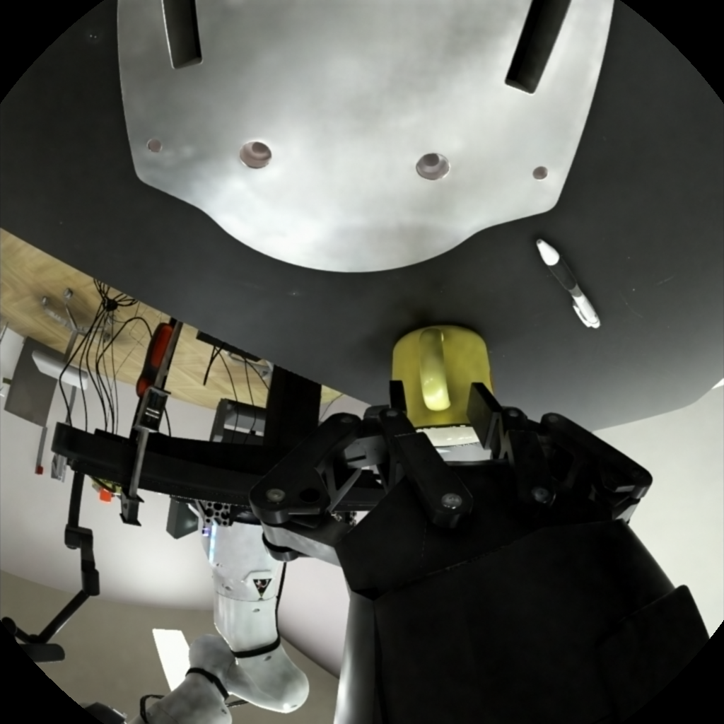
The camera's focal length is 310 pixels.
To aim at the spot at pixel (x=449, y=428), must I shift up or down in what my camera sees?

down

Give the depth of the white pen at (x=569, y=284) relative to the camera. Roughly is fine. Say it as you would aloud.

seventeen centimetres

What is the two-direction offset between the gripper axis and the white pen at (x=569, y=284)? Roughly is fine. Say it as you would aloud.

right by nine centimetres, up by seven centimetres

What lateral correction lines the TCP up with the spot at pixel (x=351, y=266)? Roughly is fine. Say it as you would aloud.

left by five centimetres

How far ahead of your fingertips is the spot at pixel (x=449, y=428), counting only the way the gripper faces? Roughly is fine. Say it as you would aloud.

nine centimetres

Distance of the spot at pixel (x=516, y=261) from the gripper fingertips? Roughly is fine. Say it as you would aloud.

ten centimetres

